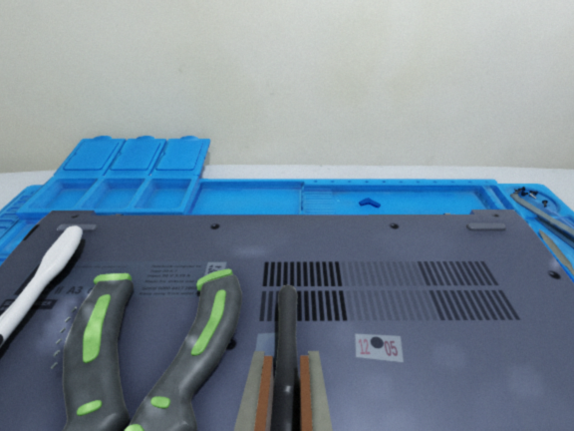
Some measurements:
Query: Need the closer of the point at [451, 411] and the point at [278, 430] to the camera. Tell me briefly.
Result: The point at [278, 430] is nearer the lens.
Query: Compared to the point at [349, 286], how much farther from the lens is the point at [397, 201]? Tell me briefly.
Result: Roughly 90 mm.
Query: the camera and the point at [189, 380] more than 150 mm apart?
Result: No
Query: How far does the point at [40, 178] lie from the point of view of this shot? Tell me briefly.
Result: The depth is 300 mm.
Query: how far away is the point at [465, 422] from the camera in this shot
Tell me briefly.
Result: Depth: 118 mm.
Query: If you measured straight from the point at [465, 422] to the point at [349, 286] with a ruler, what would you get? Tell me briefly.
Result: approx 75 mm
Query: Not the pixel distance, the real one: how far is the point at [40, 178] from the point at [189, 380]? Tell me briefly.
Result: Around 284 mm.
